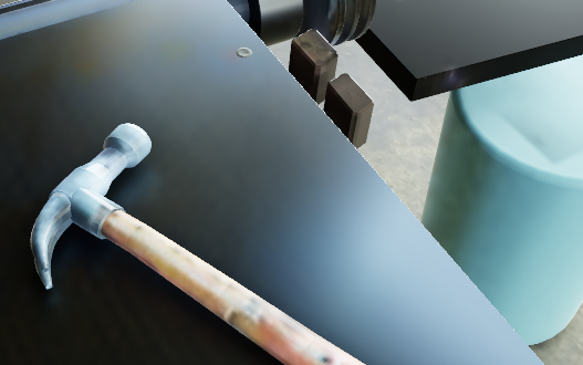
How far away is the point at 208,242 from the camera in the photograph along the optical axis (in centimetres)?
57.9

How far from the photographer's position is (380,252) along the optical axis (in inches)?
23.06

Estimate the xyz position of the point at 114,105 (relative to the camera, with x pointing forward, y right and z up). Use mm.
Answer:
(659, -132, 57)

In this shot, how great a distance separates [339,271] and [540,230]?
77.5 cm

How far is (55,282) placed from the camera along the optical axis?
0.547 metres

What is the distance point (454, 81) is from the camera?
3.911ft

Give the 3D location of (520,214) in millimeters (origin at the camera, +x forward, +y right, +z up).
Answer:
(1266, 324, -45)

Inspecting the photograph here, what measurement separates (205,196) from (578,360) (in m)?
1.099

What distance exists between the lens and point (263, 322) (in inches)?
20.14

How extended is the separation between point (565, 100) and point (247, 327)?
923mm

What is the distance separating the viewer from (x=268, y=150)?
641mm

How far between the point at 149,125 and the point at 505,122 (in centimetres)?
74.0

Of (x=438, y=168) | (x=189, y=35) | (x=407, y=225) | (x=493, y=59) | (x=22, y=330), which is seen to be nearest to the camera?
(x=22, y=330)

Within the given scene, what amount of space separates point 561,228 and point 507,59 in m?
0.255

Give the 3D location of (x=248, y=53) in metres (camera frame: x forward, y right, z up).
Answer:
(0.713, -0.035, 0.104)

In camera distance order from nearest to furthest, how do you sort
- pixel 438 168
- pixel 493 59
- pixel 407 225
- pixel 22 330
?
pixel 22 330 → pixel 407 225 → pixel 493 59 → pixel 438 168

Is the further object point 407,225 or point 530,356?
point 407,225

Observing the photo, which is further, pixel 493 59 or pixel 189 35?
pixel 493 59

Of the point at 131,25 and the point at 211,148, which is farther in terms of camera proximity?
the point at 131,25

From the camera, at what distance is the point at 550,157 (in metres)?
1.223

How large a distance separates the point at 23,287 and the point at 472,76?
804mm

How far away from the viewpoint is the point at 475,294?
0.569 meters

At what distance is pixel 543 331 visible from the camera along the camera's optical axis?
1.491 meters
